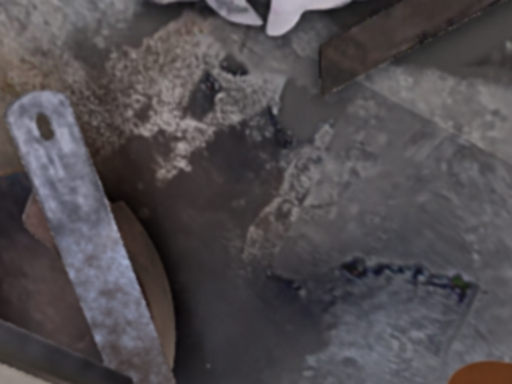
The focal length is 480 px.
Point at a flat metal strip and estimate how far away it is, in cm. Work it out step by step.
Position in the image: (117, 294)
Edges: (72, 284), (129, 262)
Apparent size = sqrt((129 - 72)^2 + (284 - 262)^2) = 61 px
Actual size ≈ 2.7 cm
Distance = focal length * actual size / apparent size = 480 * 2.7 / 61 = 21.2 cm
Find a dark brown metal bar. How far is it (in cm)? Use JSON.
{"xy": [386, 41], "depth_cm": 23.1}
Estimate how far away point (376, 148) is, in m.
0.247
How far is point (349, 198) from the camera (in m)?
0.251
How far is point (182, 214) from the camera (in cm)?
24.8
